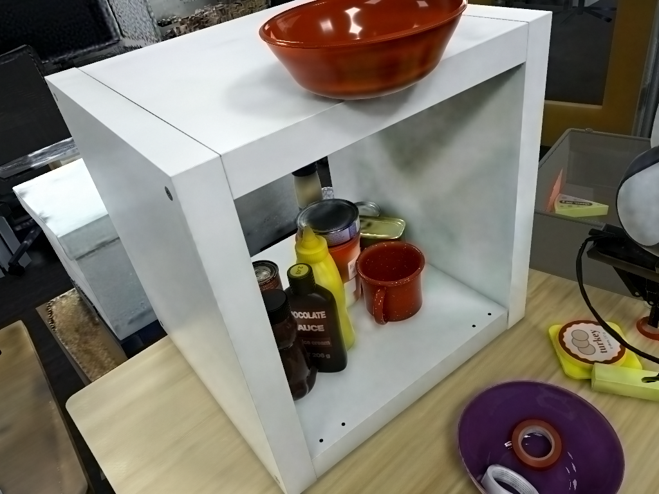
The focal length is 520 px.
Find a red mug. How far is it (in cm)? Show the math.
Pixel: (398, 261)
Opposite edges: (384, 242), (405, 319)
Apparent size = √((405 − 384)² + (319 − 242)²) = 80 px
Actual size ≈ 11.4 cm
Distance = focal length × actual size ÷ apparent size = 520 × 11.4 ÷ 80 = 74.1 cm
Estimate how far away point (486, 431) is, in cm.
58.9
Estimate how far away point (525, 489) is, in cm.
54.2
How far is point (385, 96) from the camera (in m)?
0.426
